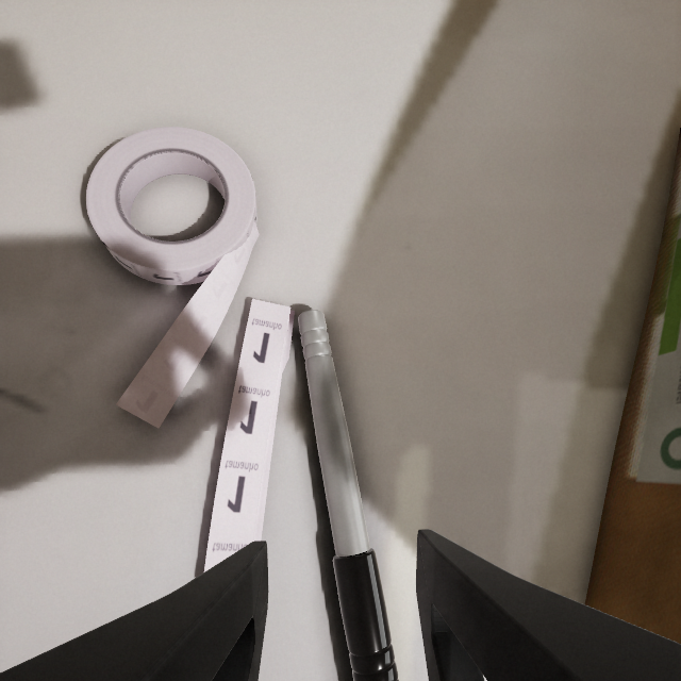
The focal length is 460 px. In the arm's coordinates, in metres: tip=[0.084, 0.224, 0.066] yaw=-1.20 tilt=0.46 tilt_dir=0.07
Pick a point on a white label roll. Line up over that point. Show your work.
White label roll: at (177, 361)
Going straight down, the gripper lands at: (311, 523)
Offset right in the picture ≈ -0.048 m
Offset up in the picture ≈ 0.054 m
Picture right, in the arm's axes = (cos(yaw), sin(yaw)) = (cos(-1.20), sin(-1.20)) = (0.362, -0.932)
Picture up, in the arm's axes = (-sin(yaw), cos(yaw)) = (0.932, 0.362)
Move = offset right × picture right + offset up × picture up = -0.048 × (0.362, -0.932) + 0.054 × (0.932, 0.362) = (0.033, 0.064) m
New position = tip + move = (0.084, 0.224) + (0.033, 0.064) = (0.117, 0.288) m
Length of the move = √(0.033² + 0.064²) = 0.072 m
Already lined up (within 0.02 m)? 0.072 ≥ 0.02, so no
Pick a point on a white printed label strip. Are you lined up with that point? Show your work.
White printed label strip: at (234, 478)
Going straight down, the gripper lands at: (311, 523)
Offset right in the picture ≈ -0.027 m
Offset up in the picture ≈ 0.016 m
Picture right, in the arm's axes = (cos(yaw), sin(yaw)) = (cos(-1.20), sin(-1.20)) = (0.362, -0.932)
Picture up, in the arm's axes = (-sin(yaw), cos(yaw)) = (0.932, 0.362)
Move = offset right × picture right + offset up × picture up = -0.027 × (0.362, -0.932) + 0.016 × (0.932, 0.362) = (0.005, 0.031) m
New position = tip + move = (0.084, 0.224) + (0.005, 0.031) = (0.089, 0.255) m
Length of the move = √(0.005² + 0.031²) = 0.031 m
Lined up (within 0.02 m)? 0.031 ≥ 0.02, so no
